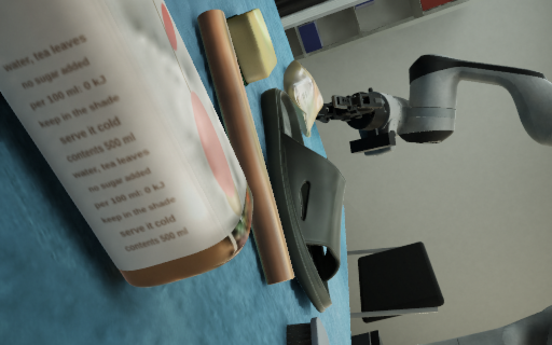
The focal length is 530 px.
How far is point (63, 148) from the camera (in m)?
0.182
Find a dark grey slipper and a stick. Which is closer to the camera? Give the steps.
Dark grey slipper: at (316, 201), depth ≈ 54.0 cm
Stick: at (280, 271), depth ≈ 42.0 cm
Comparison: 42.0 < 54.0
Closer to the camera: stick
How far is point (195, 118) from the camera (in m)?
0.195
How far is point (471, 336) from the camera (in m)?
0.918
